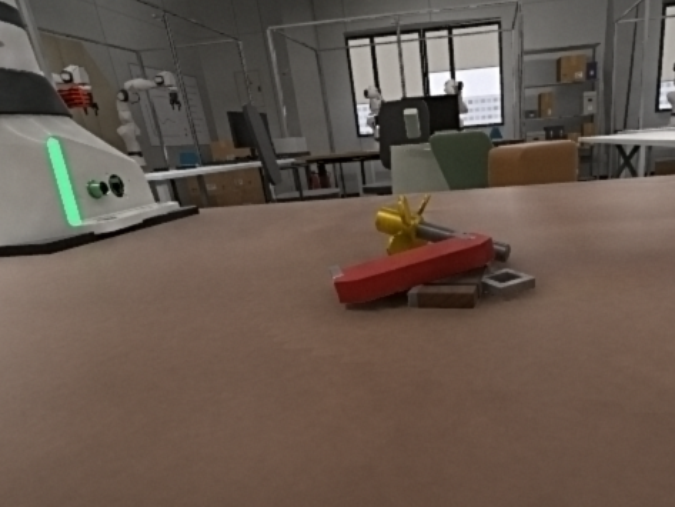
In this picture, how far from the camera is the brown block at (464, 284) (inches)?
6.8 inches
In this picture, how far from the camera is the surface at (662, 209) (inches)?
11.4 inches
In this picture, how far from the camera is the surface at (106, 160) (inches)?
21.1 inches
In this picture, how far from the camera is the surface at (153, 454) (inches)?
4.5 inches
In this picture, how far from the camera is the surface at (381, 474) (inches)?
3.4 inches
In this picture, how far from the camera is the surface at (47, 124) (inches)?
19.0 inches
